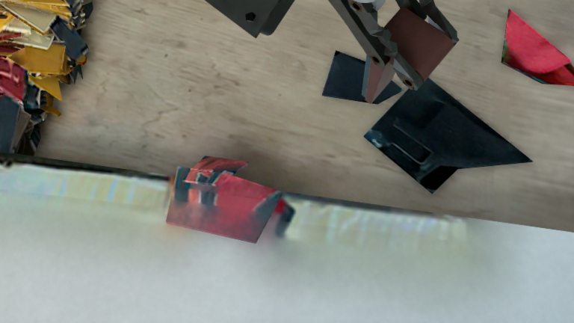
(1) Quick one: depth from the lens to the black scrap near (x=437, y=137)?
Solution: 0.449m
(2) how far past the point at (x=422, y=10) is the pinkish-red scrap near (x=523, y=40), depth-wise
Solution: 0.205m
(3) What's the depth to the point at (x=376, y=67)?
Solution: 0.287m
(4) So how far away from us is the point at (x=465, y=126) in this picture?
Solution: 0.450m
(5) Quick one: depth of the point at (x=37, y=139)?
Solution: 0.474m
